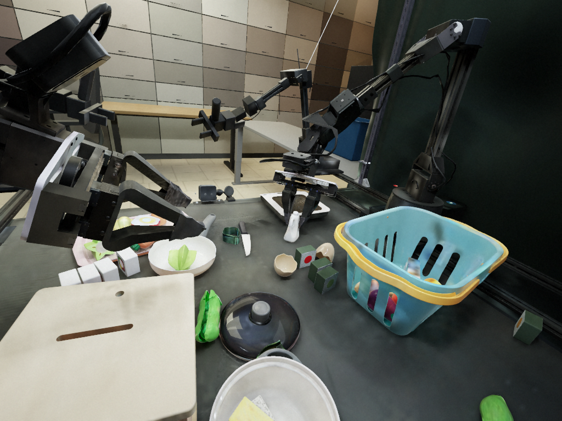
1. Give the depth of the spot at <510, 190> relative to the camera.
60.9 cm
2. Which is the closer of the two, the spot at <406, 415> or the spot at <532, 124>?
The spot at <406, 415>
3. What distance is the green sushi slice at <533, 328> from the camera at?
38.8 cm
